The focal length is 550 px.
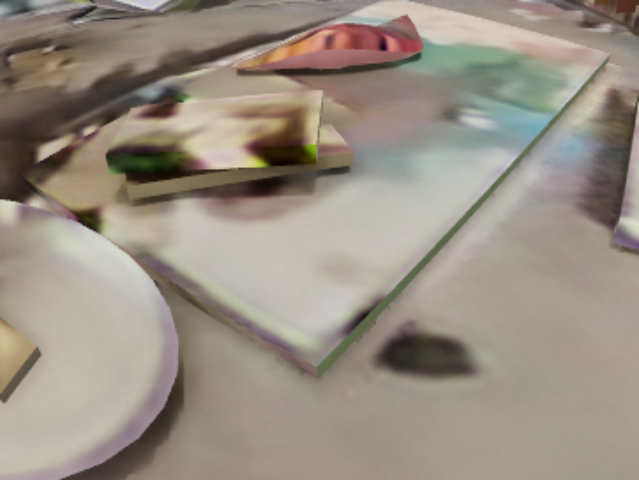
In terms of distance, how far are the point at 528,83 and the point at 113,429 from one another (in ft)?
1.242

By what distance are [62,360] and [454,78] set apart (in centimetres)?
33.8

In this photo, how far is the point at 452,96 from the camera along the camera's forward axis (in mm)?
379

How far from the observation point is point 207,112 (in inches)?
11.64

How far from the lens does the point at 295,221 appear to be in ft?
0.886

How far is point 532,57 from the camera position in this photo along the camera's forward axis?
447mm

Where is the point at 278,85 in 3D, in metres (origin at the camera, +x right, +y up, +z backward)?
(-0.032, 0.112, -0.392)

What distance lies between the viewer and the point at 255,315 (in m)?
0.224

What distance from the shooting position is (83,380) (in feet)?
0.661

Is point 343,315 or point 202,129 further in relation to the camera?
point 202,129

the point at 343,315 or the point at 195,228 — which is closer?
the point at 343,315

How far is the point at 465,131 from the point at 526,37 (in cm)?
22.7

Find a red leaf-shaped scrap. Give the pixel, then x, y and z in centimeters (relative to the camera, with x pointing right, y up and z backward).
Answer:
(387,46), at (5.1, 14.9, -40.3)

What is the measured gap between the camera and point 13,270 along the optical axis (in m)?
0.248

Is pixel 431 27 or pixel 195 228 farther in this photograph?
pixel 431 27

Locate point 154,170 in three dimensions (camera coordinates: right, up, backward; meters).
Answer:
(-0.085, 0.034, -0.270)

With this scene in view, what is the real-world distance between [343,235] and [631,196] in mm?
163

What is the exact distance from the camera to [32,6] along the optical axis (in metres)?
0.612

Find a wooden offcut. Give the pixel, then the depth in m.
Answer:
(235, 138), 0.273 m
